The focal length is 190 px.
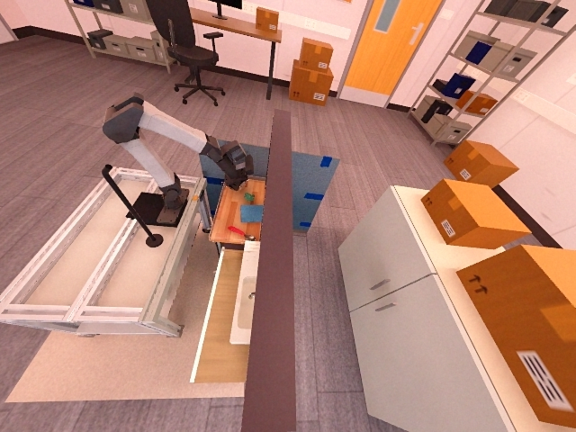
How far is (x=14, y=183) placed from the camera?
131.3 centimetres

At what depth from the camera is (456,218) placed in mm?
706

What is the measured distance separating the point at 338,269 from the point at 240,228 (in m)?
0.855

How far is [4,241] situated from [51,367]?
0.833 metres

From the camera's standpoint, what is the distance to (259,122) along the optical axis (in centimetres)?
241.8

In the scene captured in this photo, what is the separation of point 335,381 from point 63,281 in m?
1.233

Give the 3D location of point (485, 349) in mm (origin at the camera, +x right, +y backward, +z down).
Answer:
(544, -518, 368)

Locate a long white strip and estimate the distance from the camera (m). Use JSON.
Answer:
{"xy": [202, 335], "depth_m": 0.635}

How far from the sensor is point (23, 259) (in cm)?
104.8

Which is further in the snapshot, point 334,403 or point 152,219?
point 334,403

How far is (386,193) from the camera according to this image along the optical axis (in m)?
0.927

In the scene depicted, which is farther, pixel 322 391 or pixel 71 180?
pixel 71 180

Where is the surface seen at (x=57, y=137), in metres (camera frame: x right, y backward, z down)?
(-2.017, -1.642, -0.688)

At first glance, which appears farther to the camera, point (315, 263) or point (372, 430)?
point (315, 263)

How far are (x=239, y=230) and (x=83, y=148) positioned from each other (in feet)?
6.175

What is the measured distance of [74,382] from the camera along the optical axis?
808 millimetres

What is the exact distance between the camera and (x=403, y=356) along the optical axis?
2.369 feet

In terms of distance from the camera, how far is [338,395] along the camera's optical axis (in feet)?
3.084
